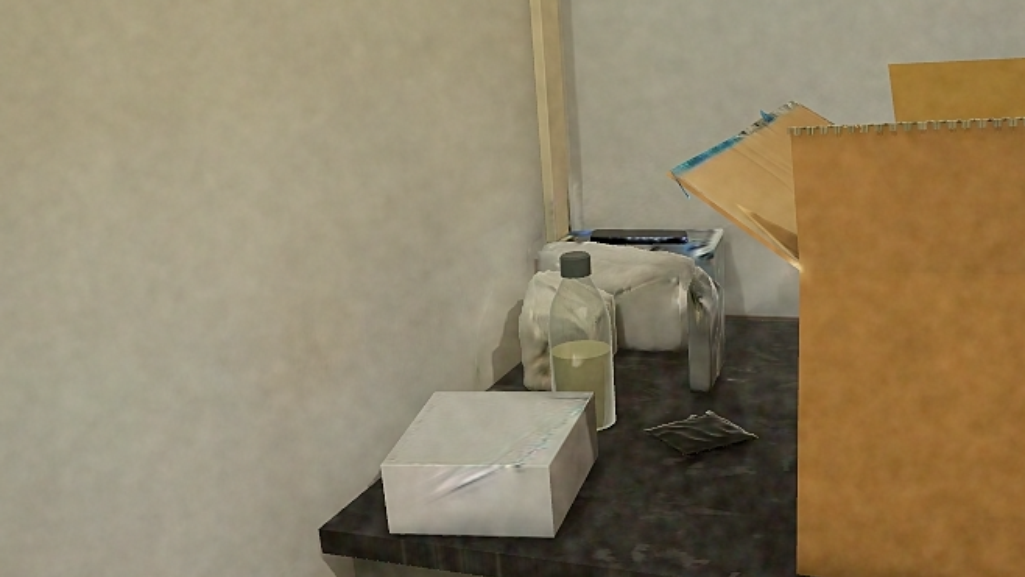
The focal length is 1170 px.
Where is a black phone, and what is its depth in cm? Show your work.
Pixel: (673, 234)
Opposite edges: (590, 237), (688, 237)
Apparent size = 688 - 590 = 98 px
True size ≈ 11.8 cm
Distance from the camera = focal length × true size / apparent size = 1170 × 11.8 / 98 = 140.9 cm
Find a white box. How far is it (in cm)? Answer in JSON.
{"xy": [438, 488], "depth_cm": 95.4}
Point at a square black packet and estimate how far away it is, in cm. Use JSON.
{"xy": [707, 432], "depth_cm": 110.2}
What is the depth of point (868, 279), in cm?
75.4
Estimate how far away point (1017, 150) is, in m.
0.673
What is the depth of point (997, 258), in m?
0.712
